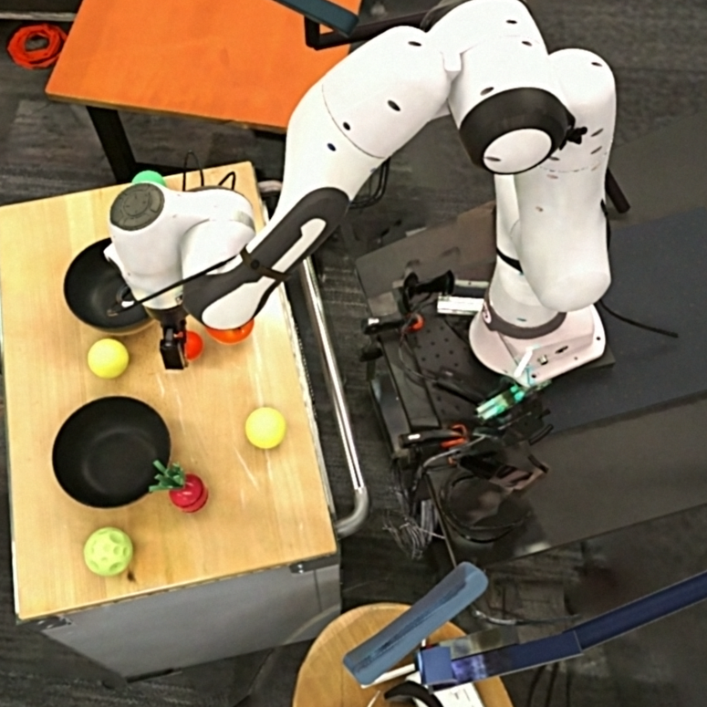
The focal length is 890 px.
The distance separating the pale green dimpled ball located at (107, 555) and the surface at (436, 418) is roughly 0.6m.
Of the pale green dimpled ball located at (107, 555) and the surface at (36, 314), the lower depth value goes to the pale green dimpled ball located at (107, 555).
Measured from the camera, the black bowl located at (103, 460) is 1.3m away.
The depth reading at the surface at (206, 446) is 1.3m.
